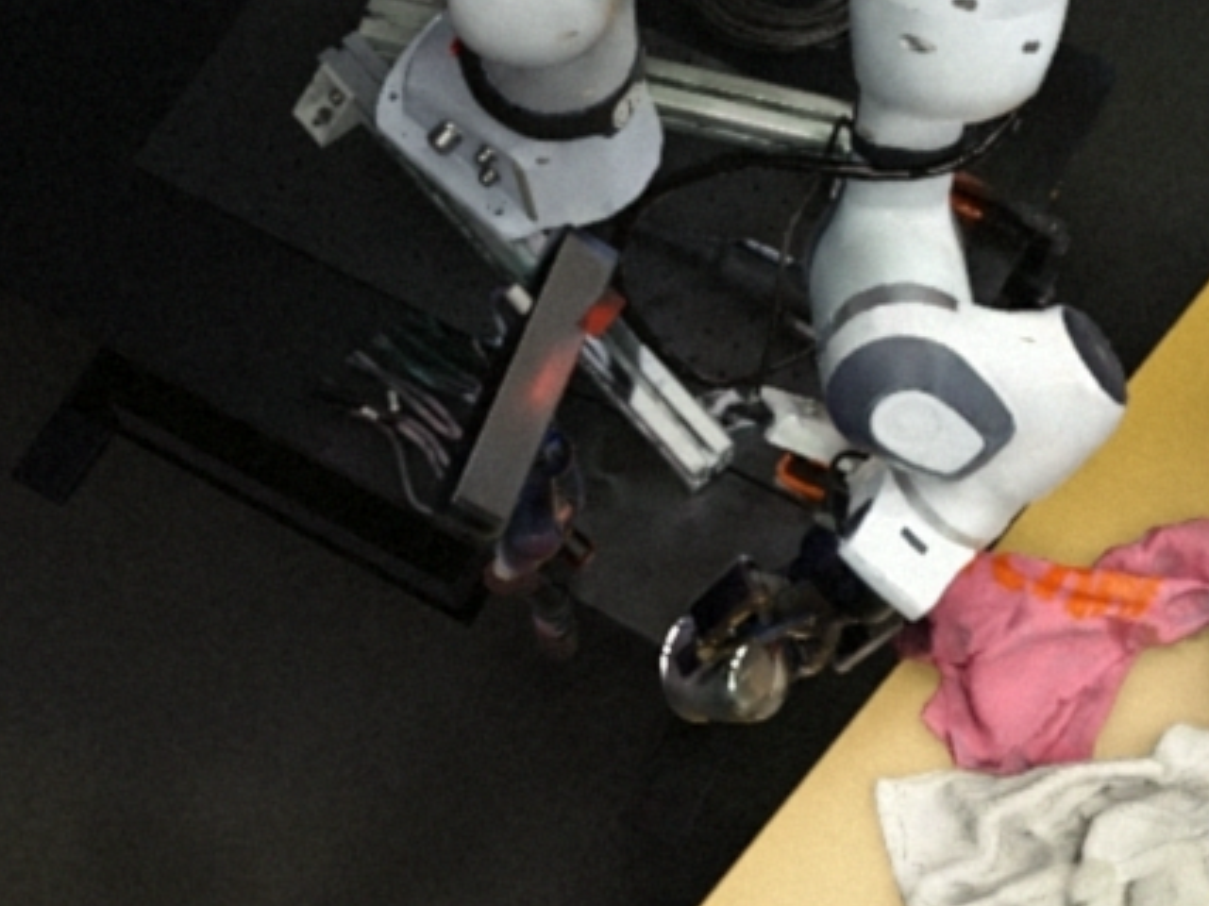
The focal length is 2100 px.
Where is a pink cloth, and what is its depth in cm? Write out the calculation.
Pixel: (1040, 686)
Endpoints: (943, 741), (1173, 524)
Apparent span = √((1173 - 943)² + (741 - 524)²) = 316 px
Actual span ≈ 23.7 cm
Depth = focal length · actual span / apparent span = 2100 · 23.7 / 316 = 157.5 cm
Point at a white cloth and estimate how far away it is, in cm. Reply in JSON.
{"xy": [1148, 847], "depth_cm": 143.2}
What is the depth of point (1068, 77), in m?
1.70
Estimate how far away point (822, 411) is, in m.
1.35
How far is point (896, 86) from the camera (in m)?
1.06
